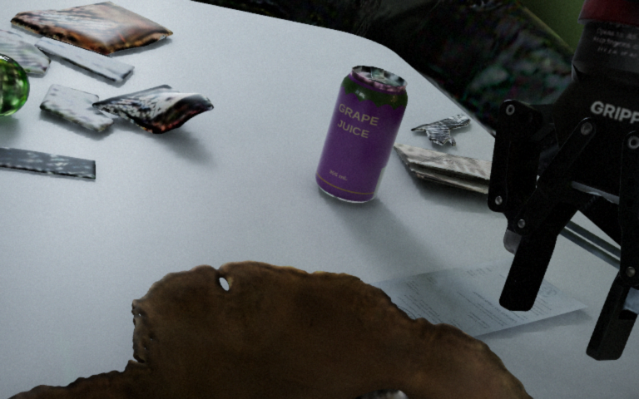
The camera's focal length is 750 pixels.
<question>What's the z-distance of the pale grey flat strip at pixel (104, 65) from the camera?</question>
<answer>89 centimetres</answer>
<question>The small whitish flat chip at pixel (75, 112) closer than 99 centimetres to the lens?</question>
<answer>Yes</answer>
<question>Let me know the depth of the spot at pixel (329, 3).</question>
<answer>195 centimetres</answer>
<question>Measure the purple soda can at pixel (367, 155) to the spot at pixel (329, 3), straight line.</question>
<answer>133 centimetres</answer>
